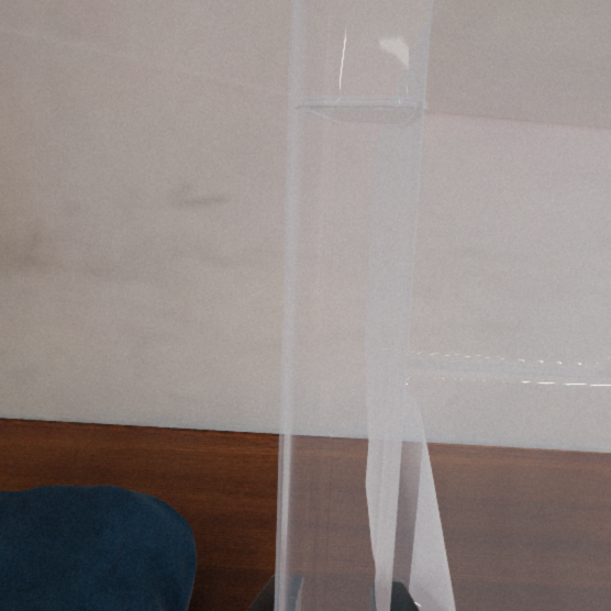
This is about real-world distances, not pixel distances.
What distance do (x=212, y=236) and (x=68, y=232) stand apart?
0.316 ft

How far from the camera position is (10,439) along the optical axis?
475 millimetres

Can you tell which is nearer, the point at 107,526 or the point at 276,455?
the point at 107,526

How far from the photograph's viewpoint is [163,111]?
43.1cm

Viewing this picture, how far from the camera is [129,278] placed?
18.34 inches

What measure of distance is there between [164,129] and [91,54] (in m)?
0.061

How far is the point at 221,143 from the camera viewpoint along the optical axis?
43.5 cm

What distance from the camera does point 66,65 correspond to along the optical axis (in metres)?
0.424

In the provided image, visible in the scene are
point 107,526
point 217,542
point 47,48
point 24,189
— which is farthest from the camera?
point 24,189

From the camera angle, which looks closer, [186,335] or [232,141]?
[232,141]

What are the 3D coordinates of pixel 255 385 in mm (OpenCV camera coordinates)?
(-36, 57, 487)

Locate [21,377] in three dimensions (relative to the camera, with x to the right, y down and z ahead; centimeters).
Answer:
(-20.4, 5.2, 49.2)

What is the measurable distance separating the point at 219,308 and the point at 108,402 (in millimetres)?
111

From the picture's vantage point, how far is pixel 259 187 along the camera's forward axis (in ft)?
1.453

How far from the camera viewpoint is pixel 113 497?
0.302 m

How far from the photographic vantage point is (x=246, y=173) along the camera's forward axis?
17.34 inches

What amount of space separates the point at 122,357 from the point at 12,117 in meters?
0.173

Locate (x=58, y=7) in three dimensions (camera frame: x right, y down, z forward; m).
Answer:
(-0.149, -0.180, 0.414)

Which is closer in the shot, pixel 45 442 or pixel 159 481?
pixel 159 481

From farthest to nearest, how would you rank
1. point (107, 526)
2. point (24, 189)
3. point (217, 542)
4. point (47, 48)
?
point (24, 189) > point (47, 48) > point (217, 542) > point (107, 526)

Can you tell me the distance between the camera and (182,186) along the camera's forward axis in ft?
1.459

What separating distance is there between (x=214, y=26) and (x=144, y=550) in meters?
0.301

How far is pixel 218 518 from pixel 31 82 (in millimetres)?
291
